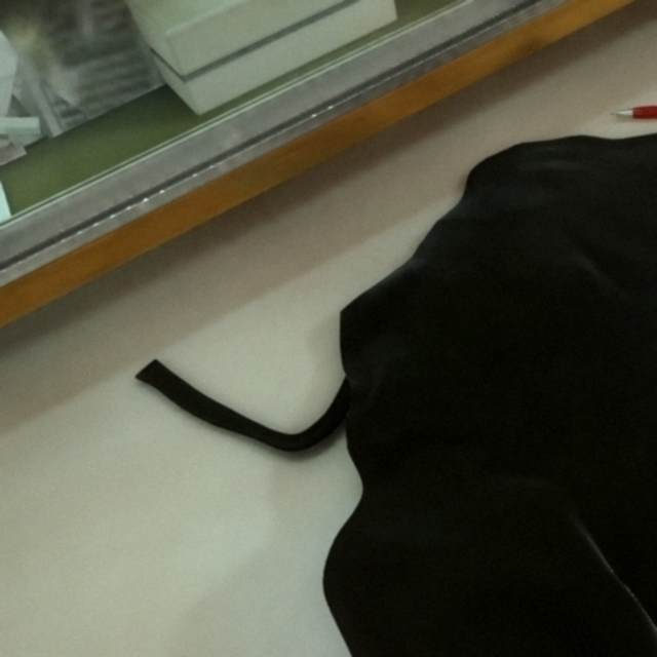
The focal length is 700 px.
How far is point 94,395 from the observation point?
50.7cm

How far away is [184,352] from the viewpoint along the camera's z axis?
51.6 centimetres

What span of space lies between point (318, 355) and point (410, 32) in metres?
0.238

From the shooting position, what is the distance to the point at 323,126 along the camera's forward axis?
0.491m

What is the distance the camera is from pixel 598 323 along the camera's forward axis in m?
0.385

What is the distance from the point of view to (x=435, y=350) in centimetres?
40.9

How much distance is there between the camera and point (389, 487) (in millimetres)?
350

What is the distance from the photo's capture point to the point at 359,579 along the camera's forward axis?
296 millimetres

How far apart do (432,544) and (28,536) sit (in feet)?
0.874

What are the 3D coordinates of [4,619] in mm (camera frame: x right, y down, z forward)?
(-182, 164, 397)

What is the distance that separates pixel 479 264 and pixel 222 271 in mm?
220

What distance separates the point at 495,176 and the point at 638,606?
359mm

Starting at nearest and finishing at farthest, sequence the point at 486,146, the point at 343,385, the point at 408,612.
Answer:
1. the point at 408,612
2. the point at 343,385
3. the point at 486,146

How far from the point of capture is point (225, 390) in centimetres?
47.9

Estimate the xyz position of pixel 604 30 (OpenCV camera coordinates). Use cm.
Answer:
(27.2, -29.4, 69.6)

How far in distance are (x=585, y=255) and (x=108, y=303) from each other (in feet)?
1.216

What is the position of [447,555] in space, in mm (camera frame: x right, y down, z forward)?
(50, 95, 296)

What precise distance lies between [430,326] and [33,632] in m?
0.282

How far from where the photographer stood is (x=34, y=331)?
0.578 m

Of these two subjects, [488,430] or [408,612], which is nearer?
[408,612]

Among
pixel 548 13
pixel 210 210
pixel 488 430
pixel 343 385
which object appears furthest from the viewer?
pixel 548 13

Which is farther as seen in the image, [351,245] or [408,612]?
[351,245]
